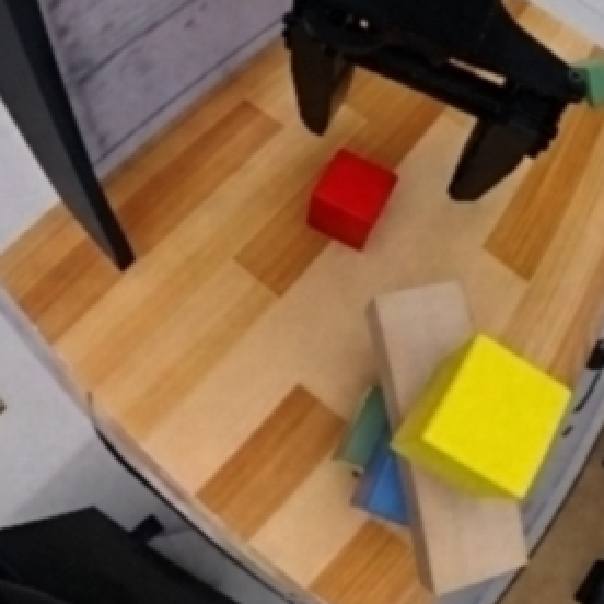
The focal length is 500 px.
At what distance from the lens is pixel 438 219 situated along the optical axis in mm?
242

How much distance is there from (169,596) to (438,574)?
1.639 feet

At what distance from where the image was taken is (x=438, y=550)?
125 millimetres

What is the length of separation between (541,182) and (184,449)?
0.226m

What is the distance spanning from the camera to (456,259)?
0.773ft

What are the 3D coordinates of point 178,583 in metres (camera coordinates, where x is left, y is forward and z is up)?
(0.146, 0.570, -0.367)

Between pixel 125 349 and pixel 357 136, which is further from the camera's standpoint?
pixel 357 136

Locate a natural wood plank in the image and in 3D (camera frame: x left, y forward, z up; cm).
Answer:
(445, 521), at (-3.9, 12.8, -6.1)

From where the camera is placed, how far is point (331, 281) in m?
0.228

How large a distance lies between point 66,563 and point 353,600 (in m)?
0.353

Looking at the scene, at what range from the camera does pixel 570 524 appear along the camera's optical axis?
0.539 m

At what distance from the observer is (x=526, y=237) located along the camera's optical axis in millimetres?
243

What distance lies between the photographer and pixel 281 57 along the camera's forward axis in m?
0.271

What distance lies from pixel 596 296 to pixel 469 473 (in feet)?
0.571

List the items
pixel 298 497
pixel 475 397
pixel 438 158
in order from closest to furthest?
1. pixel 475 397
2. pixel 298 497
3. pixel 438 158

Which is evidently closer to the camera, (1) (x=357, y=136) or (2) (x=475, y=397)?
(2) (x=475, y=397)

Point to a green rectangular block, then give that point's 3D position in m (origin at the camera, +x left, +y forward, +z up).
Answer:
(373,403), at (-0.026, 0.181, -0.037)

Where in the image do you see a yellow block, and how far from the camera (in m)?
(493, 434), 0.107 m

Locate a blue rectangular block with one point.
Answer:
[384,497]

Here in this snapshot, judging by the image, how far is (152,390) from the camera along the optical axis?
8.09 inches

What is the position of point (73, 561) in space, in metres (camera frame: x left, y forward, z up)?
(0.214, 0.423, -0.267)

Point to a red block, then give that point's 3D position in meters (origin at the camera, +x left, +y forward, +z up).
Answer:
[362,180], at (-0.026, 0.212, 0.052)
